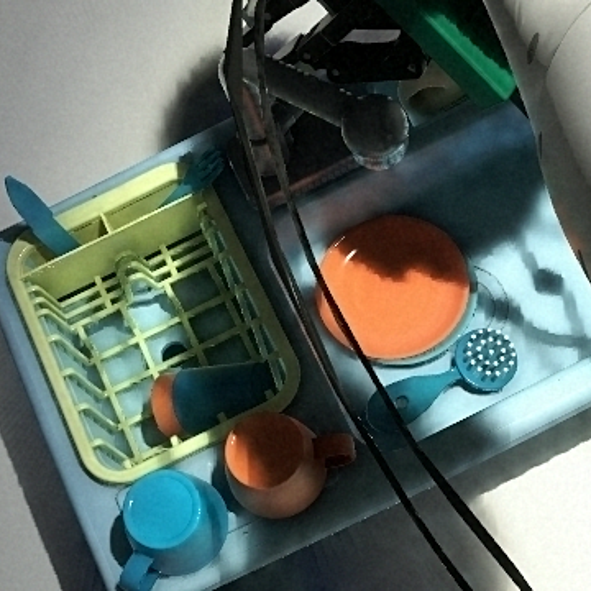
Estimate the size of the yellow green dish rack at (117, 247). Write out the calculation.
Real size: about 14.0 cm
Edges: (46, 373), (254, 273)
Apparent size = sqrt((254 - 46)^2 + (373 - 273)^2) = 231 px
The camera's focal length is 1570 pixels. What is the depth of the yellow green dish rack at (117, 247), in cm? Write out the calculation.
Distance = focal length * real size / apparent size = 1570 * 14.0 / 231 = 95.2 cm
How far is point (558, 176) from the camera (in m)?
0.43
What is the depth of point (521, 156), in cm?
102.2
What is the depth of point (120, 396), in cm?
101.1
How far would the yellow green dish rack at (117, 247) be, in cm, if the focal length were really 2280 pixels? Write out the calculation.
Distance = focal length * real size / apparent size = 2280 * 14.0 / 231 = 138.2 cm
